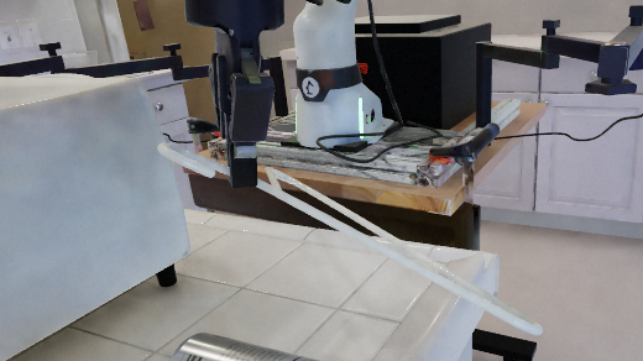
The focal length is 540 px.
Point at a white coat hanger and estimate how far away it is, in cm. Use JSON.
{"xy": [480, 299], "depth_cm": 40.3}
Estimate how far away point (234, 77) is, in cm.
38.1
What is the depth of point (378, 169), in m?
0.959
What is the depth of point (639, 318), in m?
2.007
